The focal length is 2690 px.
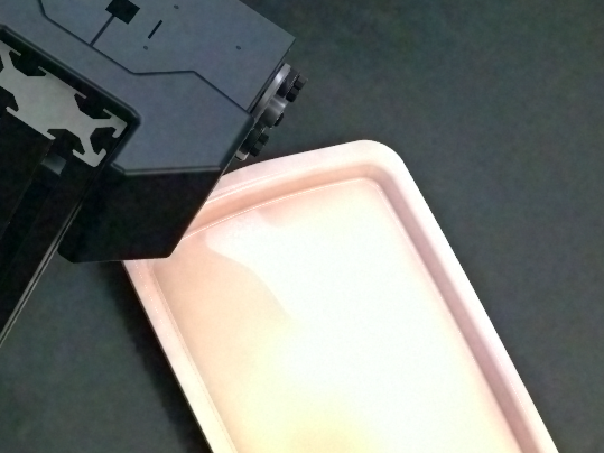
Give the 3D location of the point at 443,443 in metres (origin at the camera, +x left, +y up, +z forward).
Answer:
(-0.063, -0.096, 1.195)

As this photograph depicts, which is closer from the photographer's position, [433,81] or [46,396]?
[46,396]

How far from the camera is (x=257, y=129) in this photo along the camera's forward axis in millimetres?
742

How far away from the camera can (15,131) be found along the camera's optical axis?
690mm

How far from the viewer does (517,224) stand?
1256 mm

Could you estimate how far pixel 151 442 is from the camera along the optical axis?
1.157 m

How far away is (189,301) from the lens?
1.187 metres

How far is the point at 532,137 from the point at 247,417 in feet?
0.695

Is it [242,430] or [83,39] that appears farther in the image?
[242,430]

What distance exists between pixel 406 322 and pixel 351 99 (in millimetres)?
114

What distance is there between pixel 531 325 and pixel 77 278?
21.3 cm

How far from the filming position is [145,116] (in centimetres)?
69.8

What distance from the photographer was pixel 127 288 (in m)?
1.183

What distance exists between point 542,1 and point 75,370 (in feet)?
1.030

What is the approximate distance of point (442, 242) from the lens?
1225 millimetres

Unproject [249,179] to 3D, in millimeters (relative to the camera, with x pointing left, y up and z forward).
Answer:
(24, 21, 1208)
